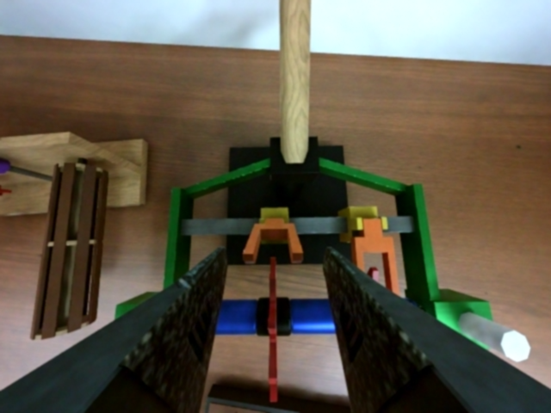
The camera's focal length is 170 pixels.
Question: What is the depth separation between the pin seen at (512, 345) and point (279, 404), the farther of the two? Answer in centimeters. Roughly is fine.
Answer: 12

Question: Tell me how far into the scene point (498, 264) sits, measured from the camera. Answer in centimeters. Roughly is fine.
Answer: 25

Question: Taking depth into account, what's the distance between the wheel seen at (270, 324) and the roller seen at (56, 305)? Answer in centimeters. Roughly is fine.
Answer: 22

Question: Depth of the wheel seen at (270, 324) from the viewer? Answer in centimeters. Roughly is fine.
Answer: 9

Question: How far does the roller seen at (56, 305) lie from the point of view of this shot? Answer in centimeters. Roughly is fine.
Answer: 16

